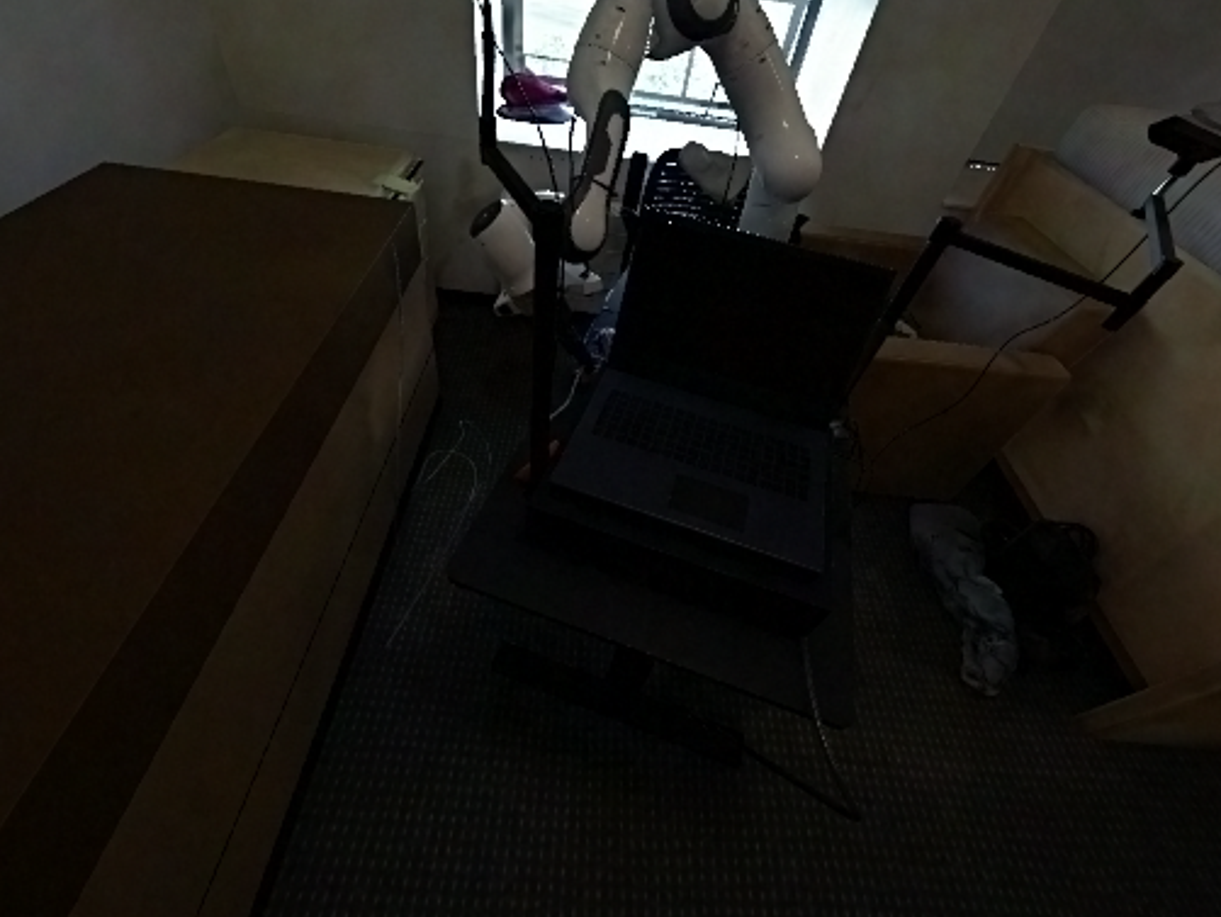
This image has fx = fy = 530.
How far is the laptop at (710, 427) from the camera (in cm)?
79.4
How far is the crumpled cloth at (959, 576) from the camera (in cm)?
151.8
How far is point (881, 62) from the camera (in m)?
1.69
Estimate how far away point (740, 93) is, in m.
0.92
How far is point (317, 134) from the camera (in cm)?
188.5
